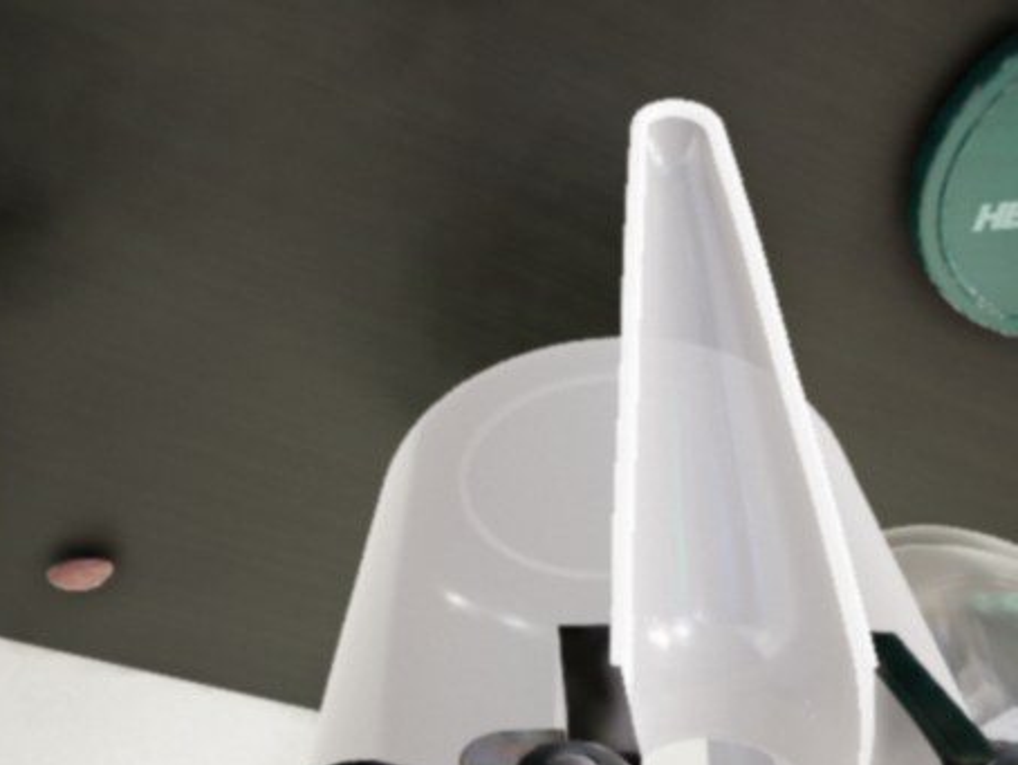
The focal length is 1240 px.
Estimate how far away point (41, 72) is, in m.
0.24
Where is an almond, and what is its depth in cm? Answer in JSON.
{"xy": [84, 573], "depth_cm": 34.2}
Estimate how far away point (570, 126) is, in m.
0.26
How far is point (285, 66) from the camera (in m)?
0.24
